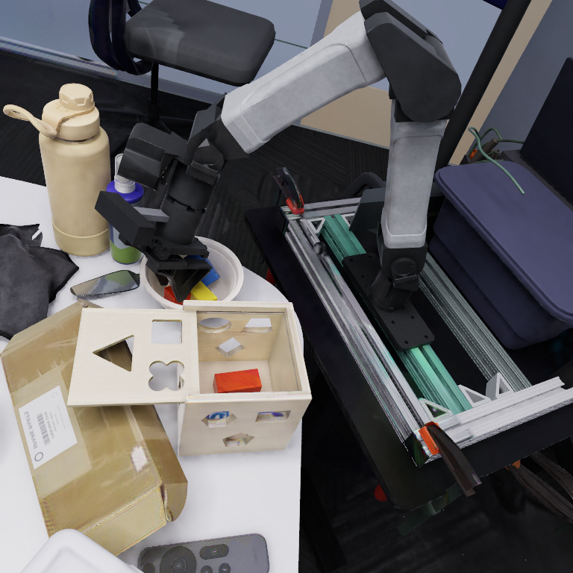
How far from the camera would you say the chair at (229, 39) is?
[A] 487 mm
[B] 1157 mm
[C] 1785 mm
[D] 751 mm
C
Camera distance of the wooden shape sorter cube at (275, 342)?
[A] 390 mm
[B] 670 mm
B
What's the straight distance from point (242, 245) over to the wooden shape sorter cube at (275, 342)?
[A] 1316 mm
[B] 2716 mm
A
